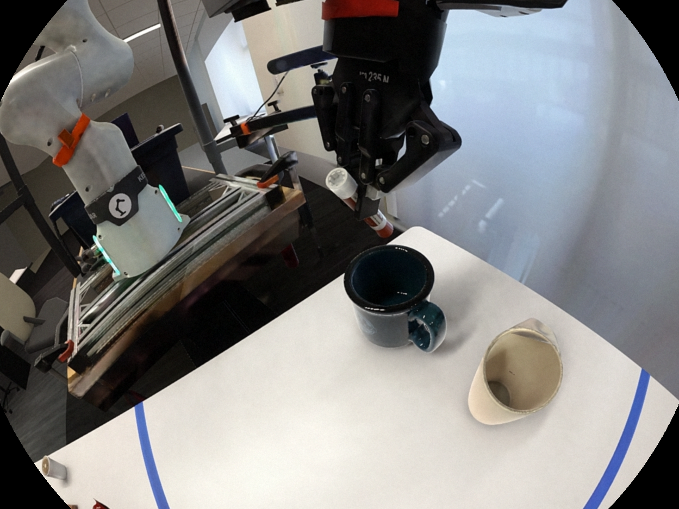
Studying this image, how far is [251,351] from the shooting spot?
13.51 inches

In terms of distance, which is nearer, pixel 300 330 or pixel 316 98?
pixel 316 98

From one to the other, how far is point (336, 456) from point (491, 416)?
16.5 cm

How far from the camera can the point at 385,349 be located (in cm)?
31.1

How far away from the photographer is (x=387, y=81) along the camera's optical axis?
4.83 inches

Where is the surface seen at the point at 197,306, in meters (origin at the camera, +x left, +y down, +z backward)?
(0.260, 0.096, -0.414)

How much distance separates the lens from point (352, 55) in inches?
4.29

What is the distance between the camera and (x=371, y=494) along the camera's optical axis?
0.590ft

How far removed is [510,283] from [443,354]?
0.17m

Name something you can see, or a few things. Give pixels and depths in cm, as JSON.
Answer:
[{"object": "marker", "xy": [341, 178], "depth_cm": 18.6}, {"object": "dark mug", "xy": [385, 296], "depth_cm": 35.8}, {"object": "beige cup", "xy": [510, 365], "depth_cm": 21.8}]

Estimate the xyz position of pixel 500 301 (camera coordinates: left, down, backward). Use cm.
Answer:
(-23.4, 6.9, -31.8)

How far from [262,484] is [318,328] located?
0.751 ft

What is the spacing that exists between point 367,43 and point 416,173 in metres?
0.08

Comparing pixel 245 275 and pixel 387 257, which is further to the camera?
pixel 245 275

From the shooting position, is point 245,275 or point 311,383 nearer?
point 311,383

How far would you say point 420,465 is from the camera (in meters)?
0.19

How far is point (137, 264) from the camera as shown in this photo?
0.32 metres

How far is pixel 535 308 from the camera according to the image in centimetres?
29.2
